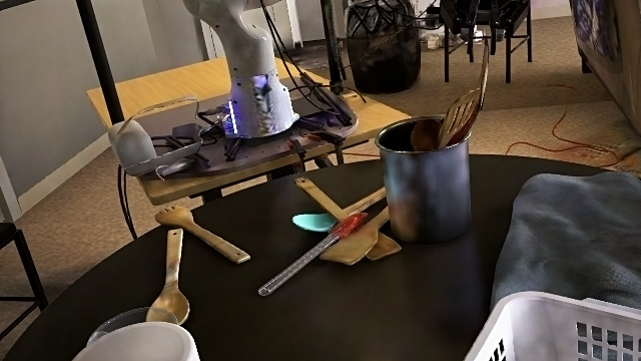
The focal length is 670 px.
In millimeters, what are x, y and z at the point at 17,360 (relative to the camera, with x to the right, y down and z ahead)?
(-411, 244, 914)

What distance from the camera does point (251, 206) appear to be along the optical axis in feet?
4.11

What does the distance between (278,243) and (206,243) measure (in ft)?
0.43

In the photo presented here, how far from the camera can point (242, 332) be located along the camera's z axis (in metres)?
0.89

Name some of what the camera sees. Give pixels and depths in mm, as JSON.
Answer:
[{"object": "wooden spoon", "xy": [180, 306], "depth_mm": 962}, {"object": "white plastic basket", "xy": [532, 317], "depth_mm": 676}, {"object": "dark spoon", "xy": [424, 141], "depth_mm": 940}, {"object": "wooden utensil", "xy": [335, 209], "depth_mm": 1138}, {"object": "silver holder", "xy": [431, 182], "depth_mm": 976}, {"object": "chair", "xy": [12, 233], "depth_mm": 2098}]

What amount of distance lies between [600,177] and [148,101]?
4.935 ft

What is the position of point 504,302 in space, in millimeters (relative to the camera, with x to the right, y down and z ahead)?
(183, 121, 671)

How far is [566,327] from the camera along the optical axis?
66.4cm

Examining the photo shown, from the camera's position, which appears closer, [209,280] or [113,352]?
[113,352]

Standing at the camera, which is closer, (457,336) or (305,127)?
(457,336)

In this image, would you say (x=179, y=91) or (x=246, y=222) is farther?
(x=179, y=91)

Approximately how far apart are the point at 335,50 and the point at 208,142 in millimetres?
454

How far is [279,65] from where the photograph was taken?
7.682ft

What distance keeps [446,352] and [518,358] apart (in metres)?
0.12

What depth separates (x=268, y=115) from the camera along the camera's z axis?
156.0 cm

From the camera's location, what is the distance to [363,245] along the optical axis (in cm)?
102.4

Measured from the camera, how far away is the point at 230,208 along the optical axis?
1260 millimetres

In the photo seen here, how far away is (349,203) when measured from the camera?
3.940 ft
